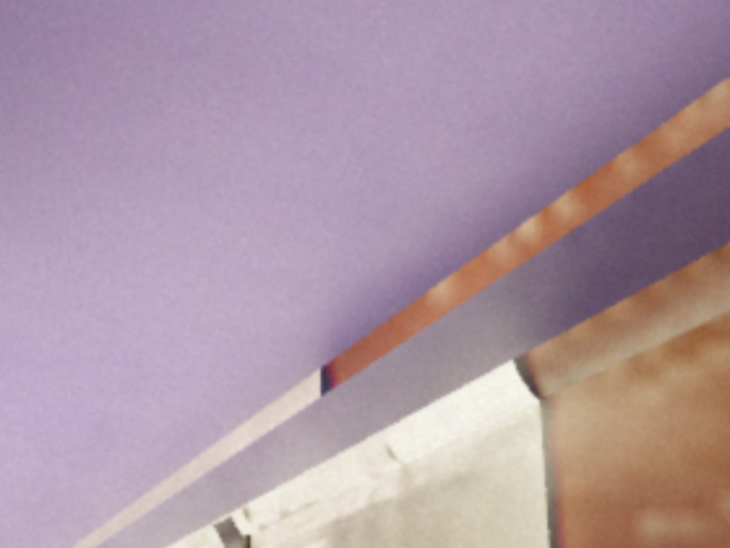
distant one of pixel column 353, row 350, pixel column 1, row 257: pixel column 353, row 350
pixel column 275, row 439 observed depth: 28cm
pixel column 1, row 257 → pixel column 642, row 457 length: 11cm
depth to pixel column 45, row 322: 21cm
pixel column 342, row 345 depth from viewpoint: 22cm
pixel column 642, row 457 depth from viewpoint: 22cm
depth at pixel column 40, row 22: 13cm
